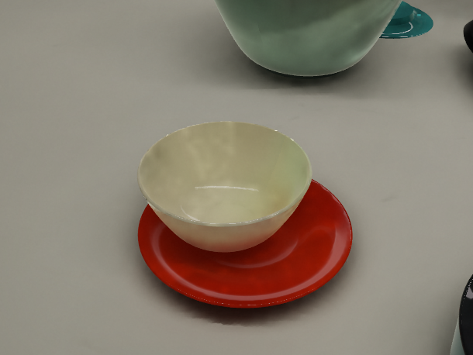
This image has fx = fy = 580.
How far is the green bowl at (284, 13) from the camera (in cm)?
40.1
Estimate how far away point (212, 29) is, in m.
0.516
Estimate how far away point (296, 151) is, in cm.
29.1
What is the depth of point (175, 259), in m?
0.261
